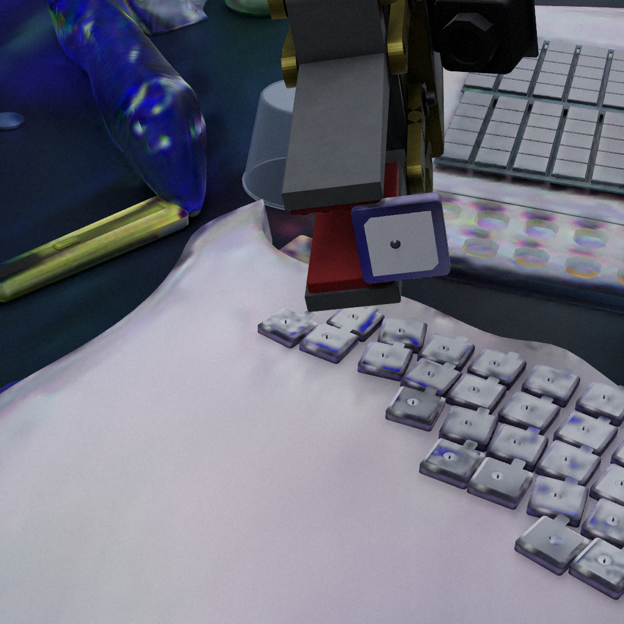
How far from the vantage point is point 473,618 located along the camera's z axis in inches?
17.78

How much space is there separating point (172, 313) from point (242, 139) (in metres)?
0.266

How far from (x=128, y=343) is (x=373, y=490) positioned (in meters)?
0.144

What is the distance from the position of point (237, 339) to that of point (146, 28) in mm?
477

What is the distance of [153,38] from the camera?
0.987m

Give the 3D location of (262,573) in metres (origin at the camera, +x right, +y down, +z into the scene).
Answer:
(-0.018, 0.096, 0.466)

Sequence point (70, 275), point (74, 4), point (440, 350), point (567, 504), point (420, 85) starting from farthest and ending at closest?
point (74, 4) > point (70, 275) > point (440, 350) > point (567, 504) > point (420, 85)

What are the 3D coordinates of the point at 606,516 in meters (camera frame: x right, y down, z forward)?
(0.114, 0.079, 0.491)

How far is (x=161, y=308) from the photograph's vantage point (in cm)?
60.8

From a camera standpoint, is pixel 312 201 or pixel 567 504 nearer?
pixel 312 201

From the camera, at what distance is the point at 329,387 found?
562 millimetres

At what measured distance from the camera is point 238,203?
30.35 inches

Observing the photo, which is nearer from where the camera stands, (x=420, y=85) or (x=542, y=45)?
(x=420, y=85)

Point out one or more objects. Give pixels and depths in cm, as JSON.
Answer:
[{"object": "grey square tile", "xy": [396, 414], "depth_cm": 53.9}, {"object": "white rectangular tray", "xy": [482, 186], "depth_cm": 78.6}]

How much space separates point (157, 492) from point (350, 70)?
228 millimetres

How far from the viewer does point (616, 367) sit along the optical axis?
2.109 feet

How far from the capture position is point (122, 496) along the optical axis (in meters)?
0.498

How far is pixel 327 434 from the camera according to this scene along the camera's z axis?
0.535 m
